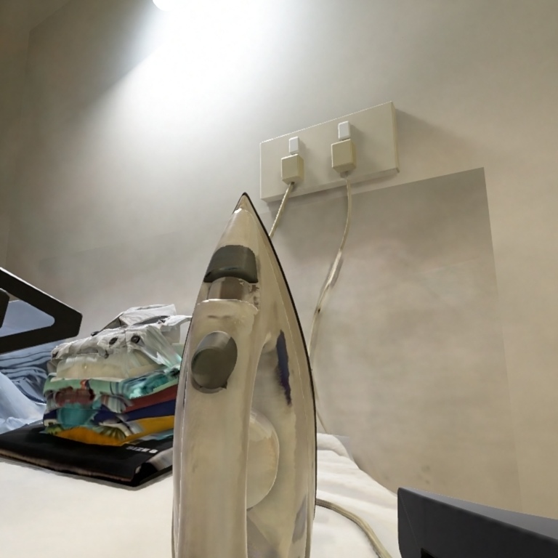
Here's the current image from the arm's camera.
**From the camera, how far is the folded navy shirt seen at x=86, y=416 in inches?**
21.4 inches.

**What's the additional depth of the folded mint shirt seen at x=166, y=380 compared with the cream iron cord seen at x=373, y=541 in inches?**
9.6 inches.

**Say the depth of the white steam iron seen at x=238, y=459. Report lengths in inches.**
5.4 inches.

